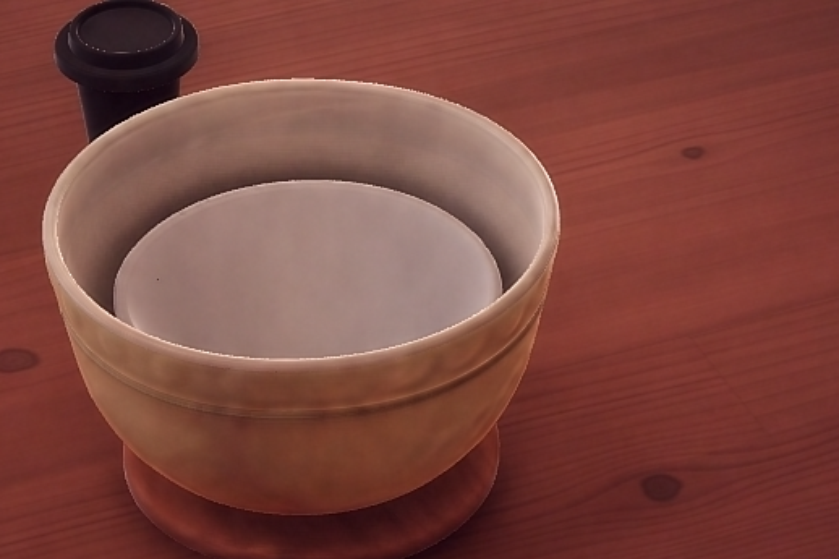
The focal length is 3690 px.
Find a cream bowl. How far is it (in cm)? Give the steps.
Location: (373, 426)
Opposite edges: (57, 297), (545, 297)
Apparent span = 545 − 57 = 488 px
Real span ≈ 10.6 cm
Depth = focal length × real span ÷ apparent span = 3690 × 10.6 ÷ 488 = 80.2 cm
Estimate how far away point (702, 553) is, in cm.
83.5
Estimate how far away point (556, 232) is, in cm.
81.7
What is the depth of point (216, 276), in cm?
86.6
